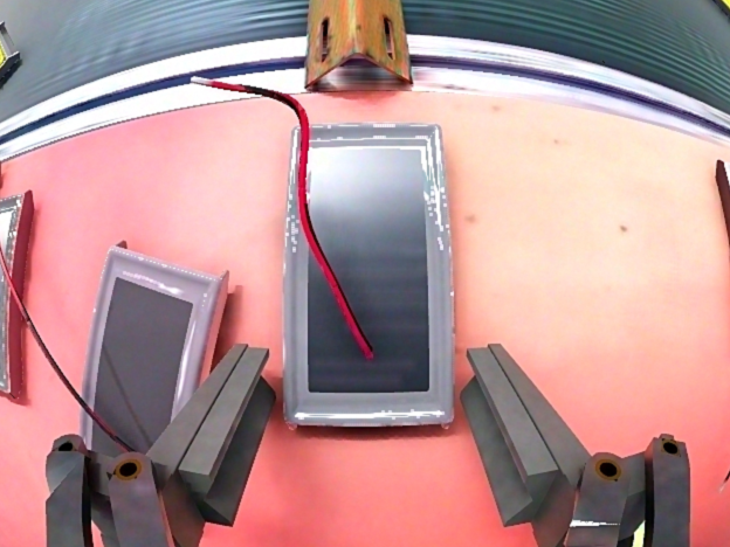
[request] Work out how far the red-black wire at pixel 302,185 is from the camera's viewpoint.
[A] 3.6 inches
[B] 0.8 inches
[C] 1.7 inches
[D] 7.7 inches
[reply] [A] 3.6 inches
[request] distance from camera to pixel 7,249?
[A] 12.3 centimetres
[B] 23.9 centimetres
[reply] [A] 12.3 centimetres
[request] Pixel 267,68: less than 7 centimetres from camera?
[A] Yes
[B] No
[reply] [B] No
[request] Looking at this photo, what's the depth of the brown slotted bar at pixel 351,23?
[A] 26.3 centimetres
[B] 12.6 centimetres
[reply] [B] 12.6 centimetres
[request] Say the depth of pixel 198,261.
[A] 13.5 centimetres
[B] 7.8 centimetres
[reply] [A] 13.5 centimetres
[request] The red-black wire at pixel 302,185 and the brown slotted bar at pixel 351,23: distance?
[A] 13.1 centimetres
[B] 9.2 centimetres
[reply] [B] 9.2 centimetres
